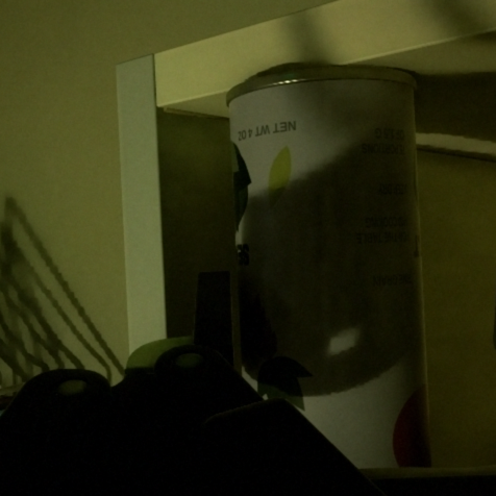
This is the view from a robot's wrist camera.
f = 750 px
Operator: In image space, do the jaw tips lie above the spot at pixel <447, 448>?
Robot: yes
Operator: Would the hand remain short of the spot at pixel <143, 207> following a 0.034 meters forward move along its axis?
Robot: no
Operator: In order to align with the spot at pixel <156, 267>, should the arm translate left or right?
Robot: left
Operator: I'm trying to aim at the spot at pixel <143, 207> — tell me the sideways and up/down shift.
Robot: 0.05 meters left / 0.02 meters up
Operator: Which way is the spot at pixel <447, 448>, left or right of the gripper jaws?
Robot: right
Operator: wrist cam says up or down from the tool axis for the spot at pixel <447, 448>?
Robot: down
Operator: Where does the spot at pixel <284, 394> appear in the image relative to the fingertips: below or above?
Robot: below
